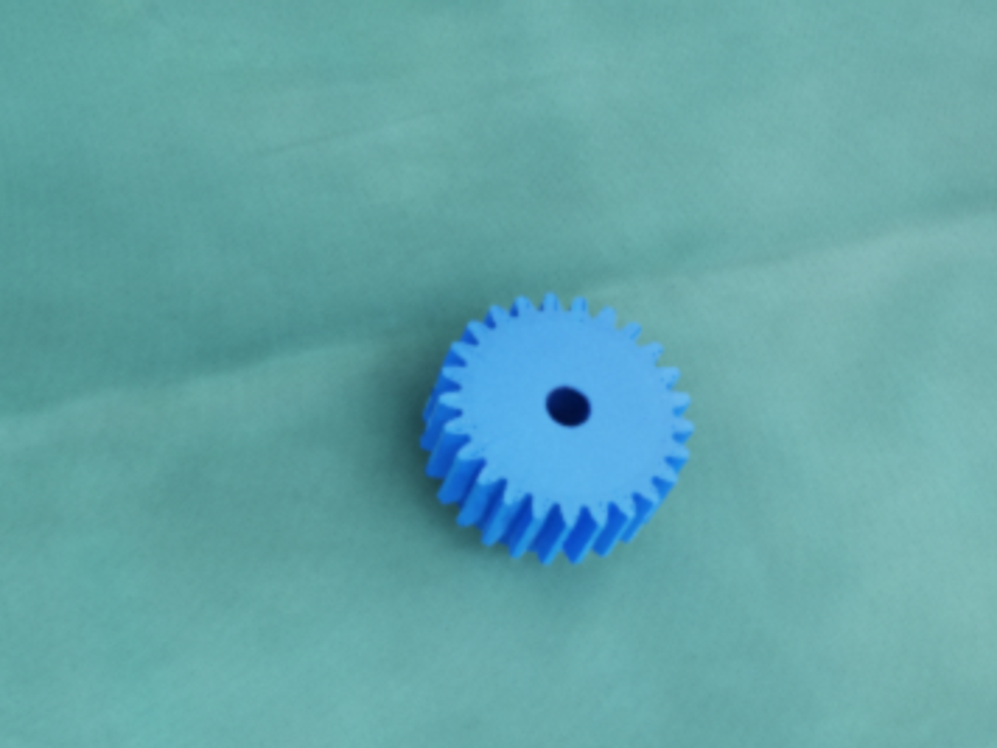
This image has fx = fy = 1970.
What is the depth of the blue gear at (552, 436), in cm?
62.4
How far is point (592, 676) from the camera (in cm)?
61.8
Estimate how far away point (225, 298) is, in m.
0.65
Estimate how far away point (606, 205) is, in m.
0.70
